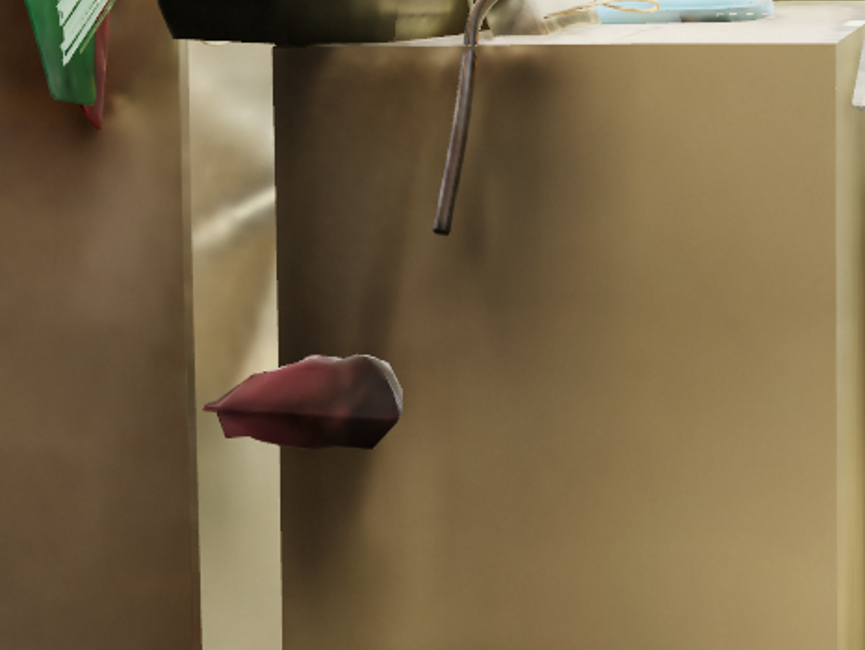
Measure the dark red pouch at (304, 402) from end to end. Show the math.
Actual size ≈ 10.8 cm
Opposite edges: (211, 402), (402, 402)
Size in the image = 402 - 211 = 191 px
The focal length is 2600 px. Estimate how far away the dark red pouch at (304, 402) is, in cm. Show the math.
Depth = focal length * actual size / size in the image = 2600 * 10.8 / 191 = 147.0 cm
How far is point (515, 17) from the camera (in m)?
1.506
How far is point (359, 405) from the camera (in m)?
1.386
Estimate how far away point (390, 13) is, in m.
1.471
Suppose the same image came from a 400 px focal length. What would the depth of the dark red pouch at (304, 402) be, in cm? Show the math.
Depth = focal length * actual size / size in the image = 400 * 10.8 / 191 = 22.6 cm
